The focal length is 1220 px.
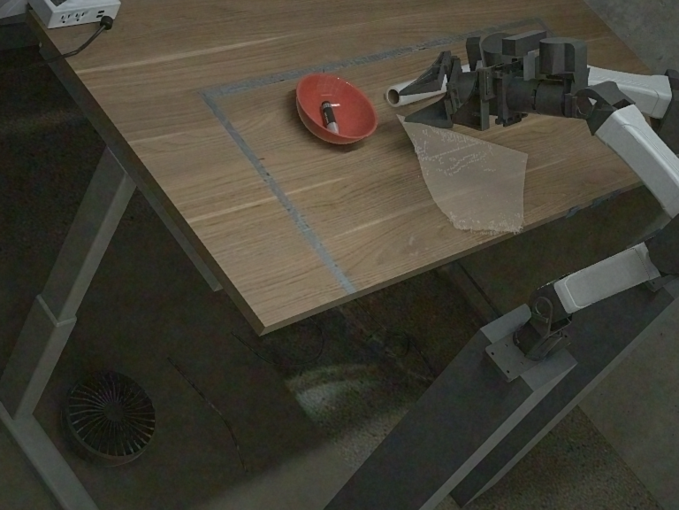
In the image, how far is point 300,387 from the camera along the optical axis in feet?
9.750

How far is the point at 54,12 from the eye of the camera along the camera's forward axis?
2054 mm

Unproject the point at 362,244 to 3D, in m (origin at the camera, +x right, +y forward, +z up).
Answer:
(0.039, 2.081, 0.017)

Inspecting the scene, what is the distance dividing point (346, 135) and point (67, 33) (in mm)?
528

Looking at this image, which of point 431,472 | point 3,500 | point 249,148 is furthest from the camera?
point 3,500

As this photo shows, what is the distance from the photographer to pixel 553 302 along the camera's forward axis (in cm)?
200.8

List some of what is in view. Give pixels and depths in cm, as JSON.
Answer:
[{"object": "clear plastic sheet", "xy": [479, 192], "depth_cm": 231.9}, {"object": "floor fan", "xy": [110, 426], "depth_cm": 255.9}, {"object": "red dish", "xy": [311, 97], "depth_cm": 225.5}]

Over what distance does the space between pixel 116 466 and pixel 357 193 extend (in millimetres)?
877

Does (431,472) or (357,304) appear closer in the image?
(431,472)

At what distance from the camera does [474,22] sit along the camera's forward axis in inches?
107.05

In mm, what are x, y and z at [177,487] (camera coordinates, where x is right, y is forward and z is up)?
(-352, 2638, -503)

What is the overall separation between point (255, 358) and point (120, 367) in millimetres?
353

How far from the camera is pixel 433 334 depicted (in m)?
3.300

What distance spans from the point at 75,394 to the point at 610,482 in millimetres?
1463

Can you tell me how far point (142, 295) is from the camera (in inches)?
115.70

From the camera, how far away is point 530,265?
335.7 centimetres

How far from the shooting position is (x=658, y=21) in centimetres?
290.0

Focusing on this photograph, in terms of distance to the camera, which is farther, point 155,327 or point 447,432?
point 155,327
